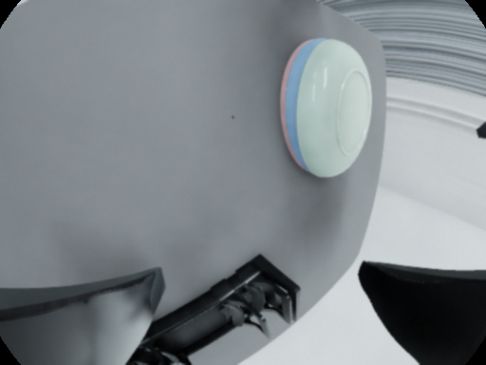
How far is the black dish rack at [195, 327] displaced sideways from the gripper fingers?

7.8 centimeters left

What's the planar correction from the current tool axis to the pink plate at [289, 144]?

4.5 centimeters right / 5.6 centimeters up

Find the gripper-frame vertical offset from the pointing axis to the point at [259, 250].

8.5 centimeters down

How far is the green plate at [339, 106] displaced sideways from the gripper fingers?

9.6 centimeters right

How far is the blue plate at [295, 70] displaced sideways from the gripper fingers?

4.7 centimeters right

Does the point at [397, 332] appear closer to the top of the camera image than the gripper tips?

no

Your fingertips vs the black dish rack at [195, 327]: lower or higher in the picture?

higher

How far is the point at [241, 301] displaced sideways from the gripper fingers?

1.0 centimeters left

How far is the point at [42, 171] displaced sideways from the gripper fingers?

15.8 centimeters left

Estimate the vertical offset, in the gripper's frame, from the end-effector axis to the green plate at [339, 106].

9.9 centimeters up

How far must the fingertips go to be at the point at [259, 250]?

about 19.6 centimeters

